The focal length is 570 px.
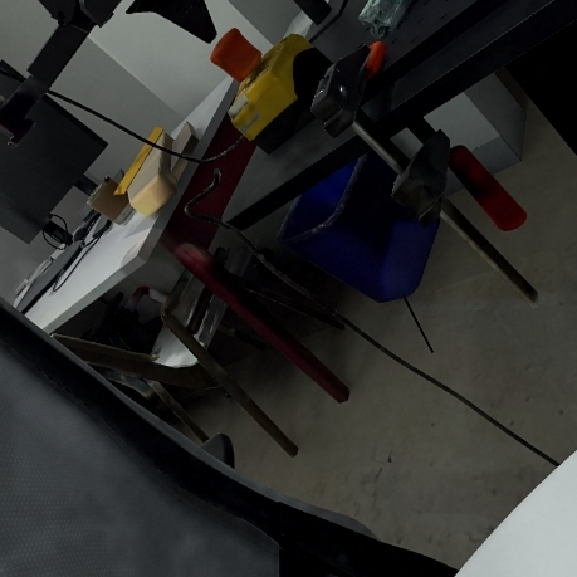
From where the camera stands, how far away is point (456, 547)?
1092 millimetres

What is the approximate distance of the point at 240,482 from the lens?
23.80 inches

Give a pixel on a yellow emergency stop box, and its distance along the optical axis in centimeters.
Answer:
(255,109), 53.7 centimeters

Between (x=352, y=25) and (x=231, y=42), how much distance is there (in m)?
0.17

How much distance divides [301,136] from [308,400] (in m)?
1.30

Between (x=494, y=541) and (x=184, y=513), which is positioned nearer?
(x=494, y=541)

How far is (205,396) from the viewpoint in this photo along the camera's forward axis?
2.29 m

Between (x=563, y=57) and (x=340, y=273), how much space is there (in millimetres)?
1269

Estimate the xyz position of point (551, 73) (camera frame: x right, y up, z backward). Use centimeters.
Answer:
(18.5, 15.2, -41.7)

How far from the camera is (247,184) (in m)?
0.57

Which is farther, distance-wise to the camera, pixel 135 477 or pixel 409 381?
pixel 409 381

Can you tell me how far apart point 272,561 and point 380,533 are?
691mm

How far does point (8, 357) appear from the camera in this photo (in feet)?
1.54

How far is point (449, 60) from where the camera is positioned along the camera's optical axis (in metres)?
0.38

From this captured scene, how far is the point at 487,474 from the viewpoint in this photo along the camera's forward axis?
1.14 m

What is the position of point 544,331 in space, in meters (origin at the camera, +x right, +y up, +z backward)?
(0.549, -0.094, -1.247)

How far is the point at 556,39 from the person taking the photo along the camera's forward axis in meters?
0.40

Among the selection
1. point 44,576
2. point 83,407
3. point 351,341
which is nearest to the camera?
point 44,576
